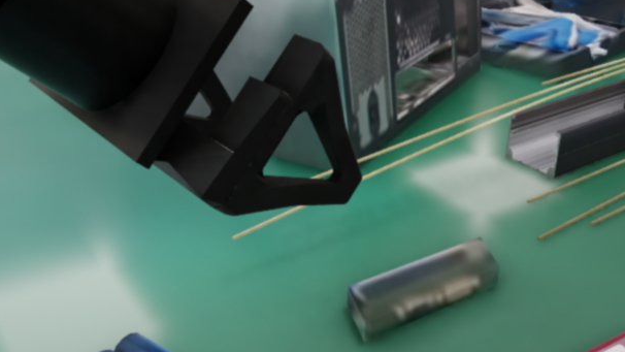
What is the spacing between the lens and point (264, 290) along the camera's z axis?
527 millimetres

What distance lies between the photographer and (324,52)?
0.858 feet

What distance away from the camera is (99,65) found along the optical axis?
257mm

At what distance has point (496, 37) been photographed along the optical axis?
95.1 cm

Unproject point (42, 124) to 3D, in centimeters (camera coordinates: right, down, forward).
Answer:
(-27.9, -5.3, 78.9)

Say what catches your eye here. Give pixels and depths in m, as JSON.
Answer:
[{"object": "grey rectangular bar", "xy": [434, 287], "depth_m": 0.504}, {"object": "black rail fixture", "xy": [614, 121], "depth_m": 0.700}]

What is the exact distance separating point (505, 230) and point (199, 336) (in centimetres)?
25.9

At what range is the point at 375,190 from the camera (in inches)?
25.97

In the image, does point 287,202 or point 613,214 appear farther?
point 613,214

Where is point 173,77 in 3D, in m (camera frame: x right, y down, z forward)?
(-0.047, -0.033, 0.257)

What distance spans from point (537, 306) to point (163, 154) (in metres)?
0.334

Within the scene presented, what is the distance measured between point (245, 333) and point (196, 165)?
0.822 ft

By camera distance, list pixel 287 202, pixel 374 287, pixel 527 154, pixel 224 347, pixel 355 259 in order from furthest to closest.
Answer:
pixel 527 154 → pixel 355 259 → pixel 374 287 → pixel 224 347 → pixel 287 202

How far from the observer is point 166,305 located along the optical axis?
51.1cm

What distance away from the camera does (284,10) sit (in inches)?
25.40

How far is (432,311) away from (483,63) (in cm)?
54.0

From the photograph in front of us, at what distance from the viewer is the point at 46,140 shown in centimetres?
75.2

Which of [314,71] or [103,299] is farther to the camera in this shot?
[103,299]
